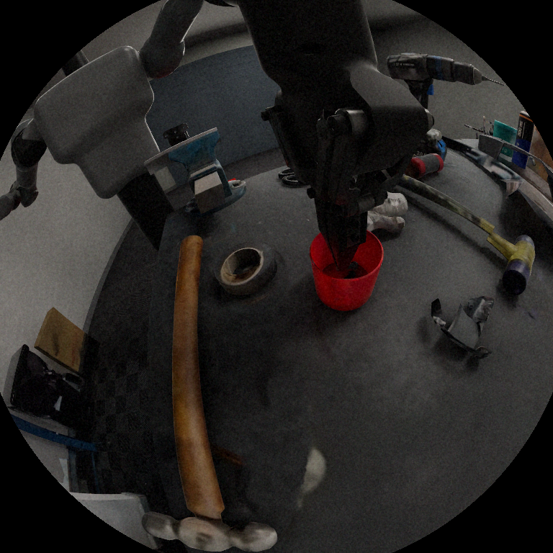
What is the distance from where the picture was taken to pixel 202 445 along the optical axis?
3.94 inches

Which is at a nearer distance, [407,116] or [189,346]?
[407,116]

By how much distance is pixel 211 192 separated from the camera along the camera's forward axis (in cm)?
24.2

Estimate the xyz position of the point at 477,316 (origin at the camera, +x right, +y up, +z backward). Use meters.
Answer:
(0.160, -0.032, -0.107)

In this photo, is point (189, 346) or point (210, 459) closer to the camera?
point (210, 459)

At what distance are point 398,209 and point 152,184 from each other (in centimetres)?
58.7

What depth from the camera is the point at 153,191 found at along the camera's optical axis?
476mm

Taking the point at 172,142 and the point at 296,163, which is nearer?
the point at 296,163

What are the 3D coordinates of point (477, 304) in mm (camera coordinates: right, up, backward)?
(170, -23, -114)

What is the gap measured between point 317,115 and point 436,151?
403 millimetres

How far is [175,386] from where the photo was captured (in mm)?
128

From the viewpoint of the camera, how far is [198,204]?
9.70 inches

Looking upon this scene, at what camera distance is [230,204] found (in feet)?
1.050

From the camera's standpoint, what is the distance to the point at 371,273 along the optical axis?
12.4 centimetres

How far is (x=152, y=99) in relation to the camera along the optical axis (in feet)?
1.023

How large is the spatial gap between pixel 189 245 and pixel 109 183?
395mm

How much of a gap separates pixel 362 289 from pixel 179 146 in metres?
0.373

